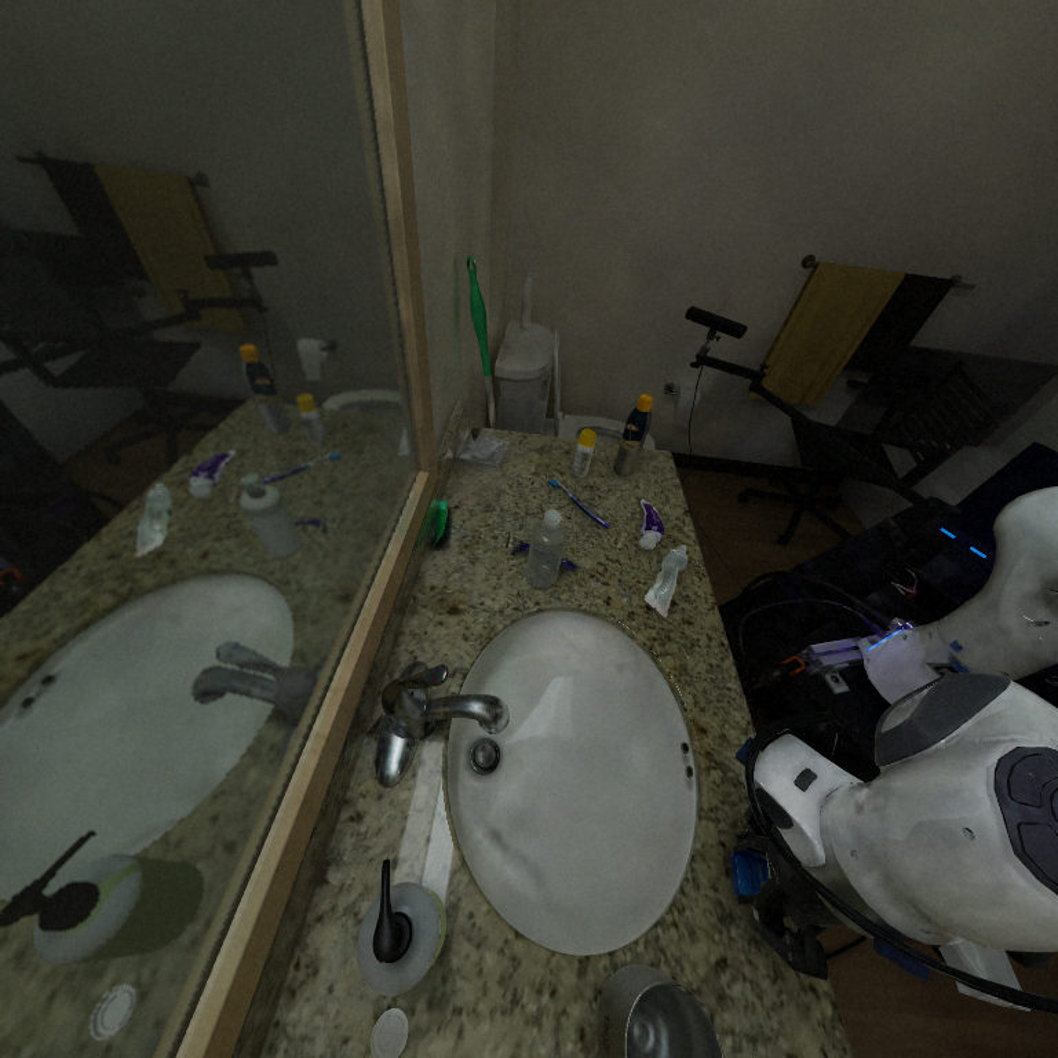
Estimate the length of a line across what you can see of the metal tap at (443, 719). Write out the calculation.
Physical size ≈ 16.5 cm
Edges: (376, 754), (491, 695)
Size in pixels = √((491 - 376)² + (754 - 695)²) = 129 px
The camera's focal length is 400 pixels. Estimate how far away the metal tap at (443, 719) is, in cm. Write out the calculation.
Distance from the camera = focal length × physical size / size in pixels = 400 × 16.5 / 129 = 51.2 cm
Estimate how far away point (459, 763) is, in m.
0.646
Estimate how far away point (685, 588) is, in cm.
75.5
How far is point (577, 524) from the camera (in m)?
0.845
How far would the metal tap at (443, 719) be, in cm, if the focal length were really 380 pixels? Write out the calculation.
Distance from the camera = focal length × physical size / size in pixels = 380 × 16.5 / 129 = 48.6 cm
